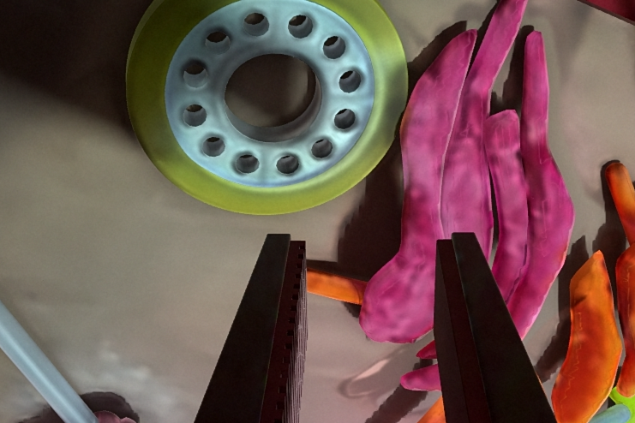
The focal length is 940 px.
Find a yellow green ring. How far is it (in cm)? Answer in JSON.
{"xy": [216, 167], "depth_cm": 23.1}
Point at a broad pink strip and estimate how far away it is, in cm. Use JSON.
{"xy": [383, 314], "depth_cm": 25.8}
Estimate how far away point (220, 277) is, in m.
0.260
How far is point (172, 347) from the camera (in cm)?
27.2
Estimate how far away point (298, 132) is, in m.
0.230
